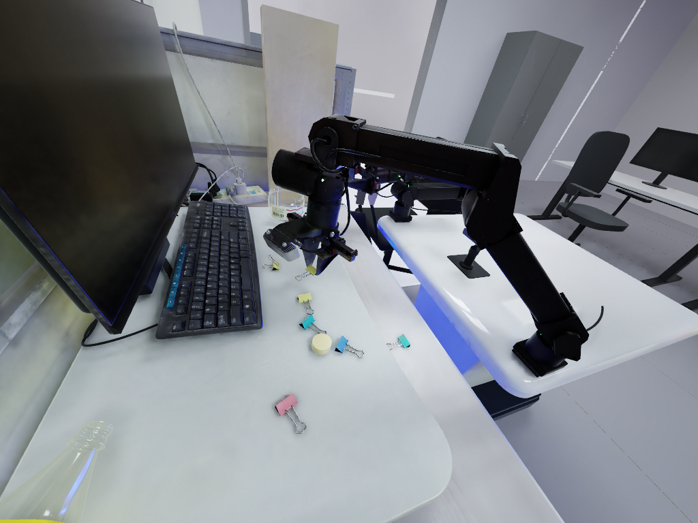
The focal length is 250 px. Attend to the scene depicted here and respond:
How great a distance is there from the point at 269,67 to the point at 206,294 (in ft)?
2.118

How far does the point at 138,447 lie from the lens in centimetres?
27.5

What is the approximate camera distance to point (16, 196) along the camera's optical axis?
193mm

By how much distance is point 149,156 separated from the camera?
16.40 inches

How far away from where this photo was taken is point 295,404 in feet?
1.087

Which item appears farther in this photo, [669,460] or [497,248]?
[669,460]

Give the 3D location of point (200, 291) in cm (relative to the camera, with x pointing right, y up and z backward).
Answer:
(-25.3, -5.1, -42.4)

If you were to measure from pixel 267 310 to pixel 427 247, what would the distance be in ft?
1.838

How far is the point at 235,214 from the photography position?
2.155 ft

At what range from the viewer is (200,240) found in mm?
536

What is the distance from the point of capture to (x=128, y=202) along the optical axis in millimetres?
343

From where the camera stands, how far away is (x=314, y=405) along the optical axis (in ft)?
1.110

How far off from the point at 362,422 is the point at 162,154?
57.7 centimetres

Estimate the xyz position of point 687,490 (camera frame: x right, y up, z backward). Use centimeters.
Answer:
(142.3, -96.4, -104.1)

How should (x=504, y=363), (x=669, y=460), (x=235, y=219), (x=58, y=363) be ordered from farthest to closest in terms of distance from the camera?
1. (x=669, y=460)
2. (x=235, y=219)
3. (x=504, y=363)
4. (x=58, y=363)

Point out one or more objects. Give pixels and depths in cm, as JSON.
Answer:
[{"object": "black keyboard", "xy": [211, 239], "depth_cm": 54.4}]

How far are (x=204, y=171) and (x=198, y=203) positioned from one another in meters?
0.317

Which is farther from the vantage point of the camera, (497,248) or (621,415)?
(621,415)
